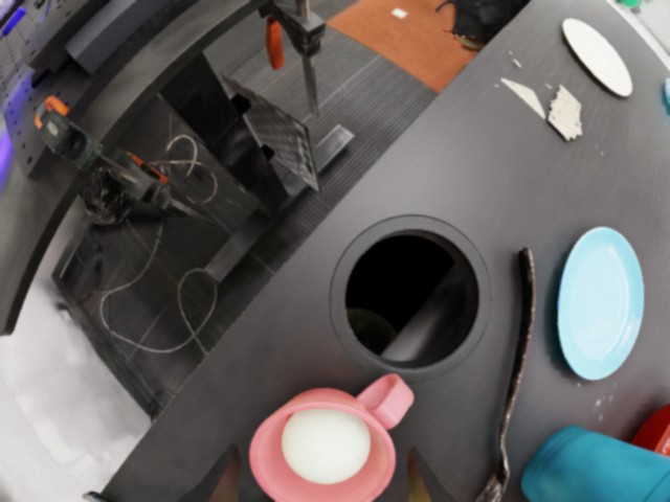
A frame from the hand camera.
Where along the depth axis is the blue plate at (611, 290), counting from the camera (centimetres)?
14.0 cm.
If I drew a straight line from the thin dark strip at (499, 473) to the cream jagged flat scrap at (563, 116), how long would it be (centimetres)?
24.2 cm.
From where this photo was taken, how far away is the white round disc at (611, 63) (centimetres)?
16.7 cm.
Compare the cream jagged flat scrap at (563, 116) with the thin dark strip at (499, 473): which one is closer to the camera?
The thin dark strip.
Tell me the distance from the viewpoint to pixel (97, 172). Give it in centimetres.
36.6 cm.
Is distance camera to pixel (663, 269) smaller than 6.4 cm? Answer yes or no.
No.
